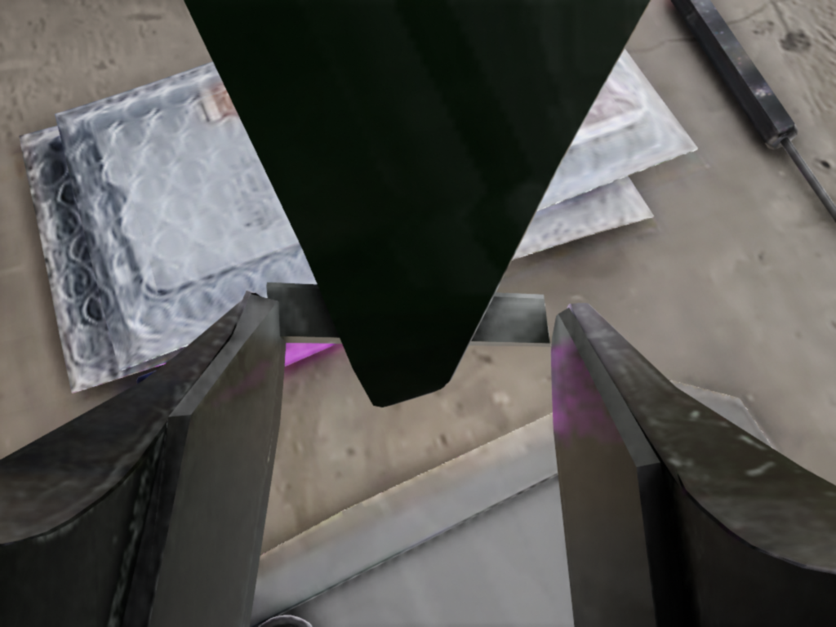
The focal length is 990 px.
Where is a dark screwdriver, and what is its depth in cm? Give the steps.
Pixel: (722, 37)
Edges: (747, 115), (775, 96)
Size in pixels = sqrt((775 - 747)**2 + (115 - 96)**2) = 34 px
Physical size ~ 1.1 cm
Depth = focal length * physical size / size in pixels = 990 * 1.1 / 34 = 32.0 cm
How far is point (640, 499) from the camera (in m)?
0.09
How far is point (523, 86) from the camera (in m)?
0.12
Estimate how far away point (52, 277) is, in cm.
28.6
